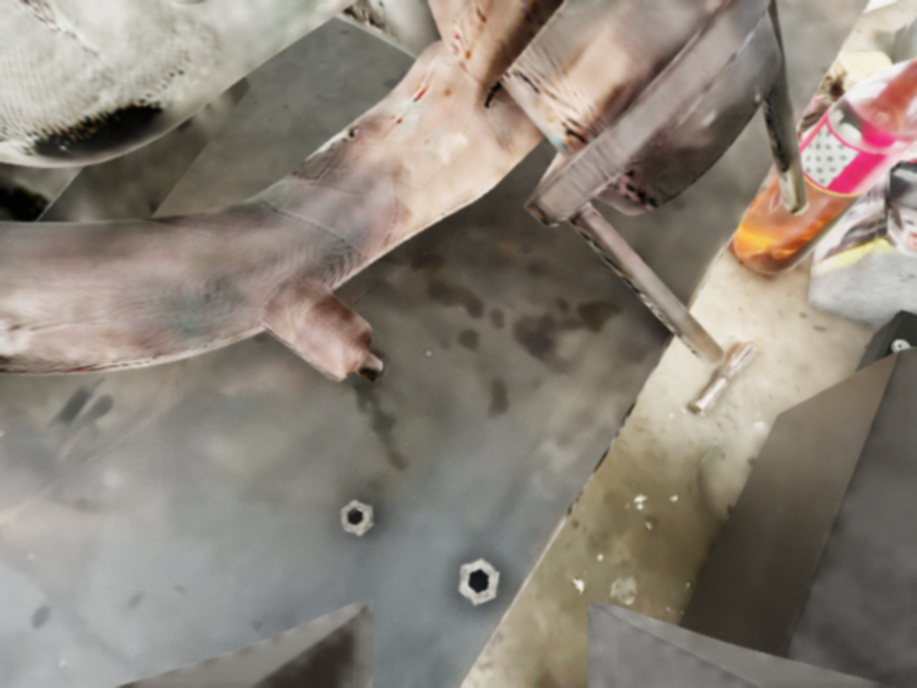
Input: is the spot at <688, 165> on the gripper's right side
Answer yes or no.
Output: yes
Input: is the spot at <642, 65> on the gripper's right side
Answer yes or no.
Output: yes
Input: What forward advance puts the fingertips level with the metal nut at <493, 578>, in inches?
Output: Around 2.3 inches to go.
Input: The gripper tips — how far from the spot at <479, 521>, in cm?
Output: I estimate 7.2 centimetres.
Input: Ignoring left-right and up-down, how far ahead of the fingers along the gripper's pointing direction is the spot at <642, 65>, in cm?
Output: Something like 4.0 centimetres.
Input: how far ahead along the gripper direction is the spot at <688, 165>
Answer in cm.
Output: 5.0 centimetres more.
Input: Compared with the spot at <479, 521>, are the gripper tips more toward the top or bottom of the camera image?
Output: The gripper tips are closer to the bottom edge than the spot at <479, 521>.
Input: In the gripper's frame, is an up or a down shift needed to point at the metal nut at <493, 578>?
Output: Shift down.
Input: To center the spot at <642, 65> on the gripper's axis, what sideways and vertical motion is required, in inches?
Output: The gripper should go 1.6 inches right and 4.6 inches up.
